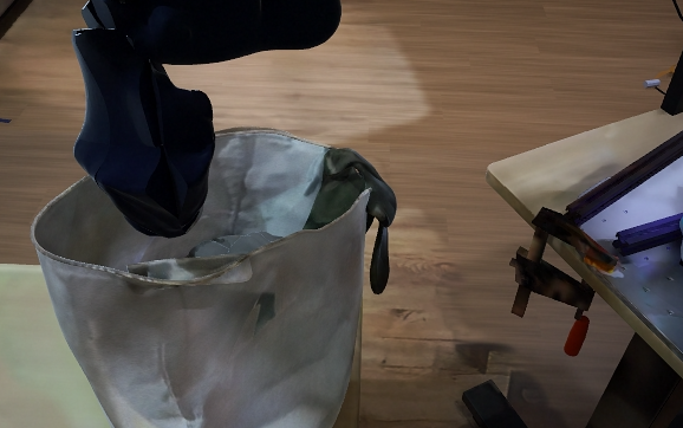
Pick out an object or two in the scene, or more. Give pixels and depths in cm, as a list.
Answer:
- dark navy garment (164, 130): 64.3 cm
- dark olive cloth (325, 206): 104.6 cm

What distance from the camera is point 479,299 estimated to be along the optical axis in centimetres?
180.7

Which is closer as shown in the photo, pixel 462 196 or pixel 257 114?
pixel 462 196

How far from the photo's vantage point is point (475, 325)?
1.746 meters

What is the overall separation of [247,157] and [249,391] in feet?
1.152

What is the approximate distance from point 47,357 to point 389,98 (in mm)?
1633

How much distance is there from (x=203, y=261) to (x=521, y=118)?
185.6cm

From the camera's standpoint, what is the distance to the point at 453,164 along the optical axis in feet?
7.238

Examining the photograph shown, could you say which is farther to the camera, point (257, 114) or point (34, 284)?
point (257, 114)

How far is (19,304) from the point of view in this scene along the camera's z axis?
1.209m

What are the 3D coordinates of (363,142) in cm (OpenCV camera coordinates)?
(7.3, -23.9, 228.4)

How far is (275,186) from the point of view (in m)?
1.085

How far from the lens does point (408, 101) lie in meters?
2.463

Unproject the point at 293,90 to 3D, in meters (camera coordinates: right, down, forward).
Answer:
(-0.176, -0.453, 2.502)

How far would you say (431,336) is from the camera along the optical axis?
1719 mm

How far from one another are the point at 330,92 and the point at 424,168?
524 millimetres

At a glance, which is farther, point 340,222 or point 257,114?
point 257,114

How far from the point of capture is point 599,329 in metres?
1.745
